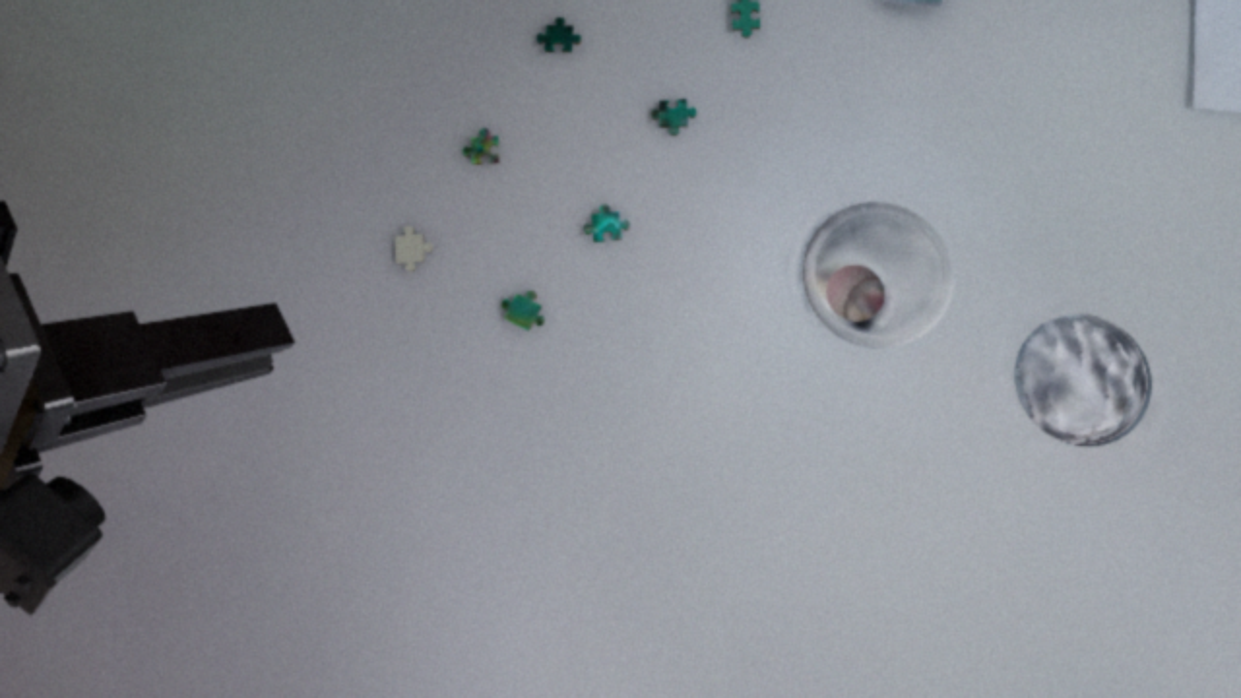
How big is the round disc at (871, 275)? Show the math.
Actual span: about 6.7 cm
Opposite edges: (802, 275), (953, 275)
Apparent span = 953 - 802 = 151 px
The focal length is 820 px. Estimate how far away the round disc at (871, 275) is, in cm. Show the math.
Distance from the camera = focal length * actual span / apparent span = 820 * 6.7 / 151 = 36.4 cm
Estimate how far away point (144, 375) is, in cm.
23.2
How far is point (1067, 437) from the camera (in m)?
0.366
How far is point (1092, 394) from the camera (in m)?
0.369
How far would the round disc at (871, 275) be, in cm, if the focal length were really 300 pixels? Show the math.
Distance from the camera = focal length * actual span / apparent span = 300 * 6.7 / 151 = 13.3 cm
